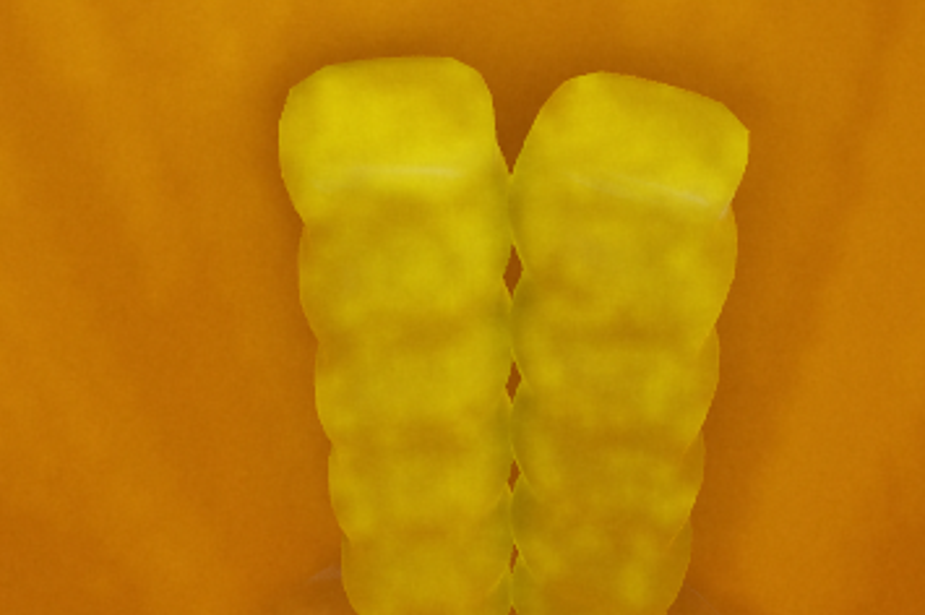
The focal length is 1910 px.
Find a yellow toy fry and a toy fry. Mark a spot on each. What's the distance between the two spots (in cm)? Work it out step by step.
Yellow toy fry: at (624, 324), depth ≈ 10.3 cm
Toy fry: at (379, 160), depth ≈ 9.6 cm
Offset across the image ≈ 1.5 cm
Depth offset = 10.3 - 9.6 = 0.7 cm
Straight-line distance = √(offset across the image² + depth offset²) = √(1.5² + 0.7²) = 1.7 cm
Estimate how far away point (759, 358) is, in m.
0.119
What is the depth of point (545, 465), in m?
0.118
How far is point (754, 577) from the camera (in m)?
0.135
